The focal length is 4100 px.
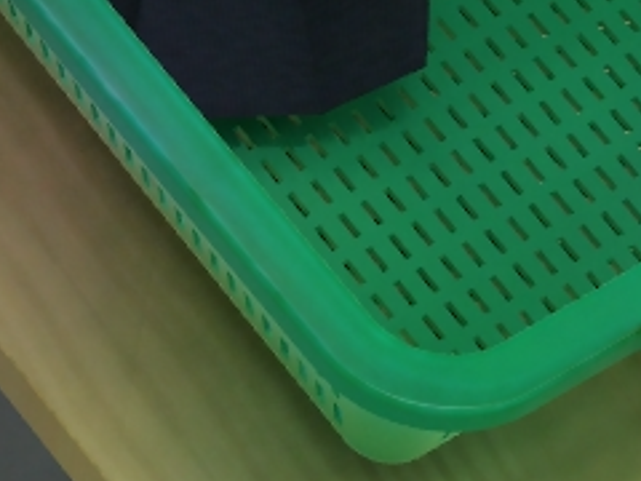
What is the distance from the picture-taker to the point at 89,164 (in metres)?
1.090

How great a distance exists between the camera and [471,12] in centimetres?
112.6

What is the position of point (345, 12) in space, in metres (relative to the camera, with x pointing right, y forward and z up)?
(0.007, 1.089, 0.061)

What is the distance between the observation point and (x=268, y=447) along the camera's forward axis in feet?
3.449

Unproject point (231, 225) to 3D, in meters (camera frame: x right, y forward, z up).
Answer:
(-0.021, 0.953, 0.003)

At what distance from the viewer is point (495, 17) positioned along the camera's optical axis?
112.6cm

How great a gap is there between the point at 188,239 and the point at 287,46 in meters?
0.063

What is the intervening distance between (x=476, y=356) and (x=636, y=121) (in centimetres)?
18.7

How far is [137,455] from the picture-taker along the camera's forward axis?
104.5 cm

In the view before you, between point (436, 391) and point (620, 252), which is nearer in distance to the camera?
point (436, 391)

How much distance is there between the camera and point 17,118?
3.592ft

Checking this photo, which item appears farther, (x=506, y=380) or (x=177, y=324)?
(x=177, y=324)

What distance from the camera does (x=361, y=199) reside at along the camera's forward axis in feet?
3.573

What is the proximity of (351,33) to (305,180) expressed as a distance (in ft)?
0.134

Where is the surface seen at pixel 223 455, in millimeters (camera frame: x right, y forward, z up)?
(-25, 1048, -55)

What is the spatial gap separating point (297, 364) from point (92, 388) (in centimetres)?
5.5

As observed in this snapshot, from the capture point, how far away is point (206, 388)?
1058 millimetres

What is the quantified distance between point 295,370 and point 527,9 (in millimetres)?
142

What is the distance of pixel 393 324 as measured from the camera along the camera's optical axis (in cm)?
107.0

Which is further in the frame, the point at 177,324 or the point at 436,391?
the point at 177,324

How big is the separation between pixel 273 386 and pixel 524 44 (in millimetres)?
130
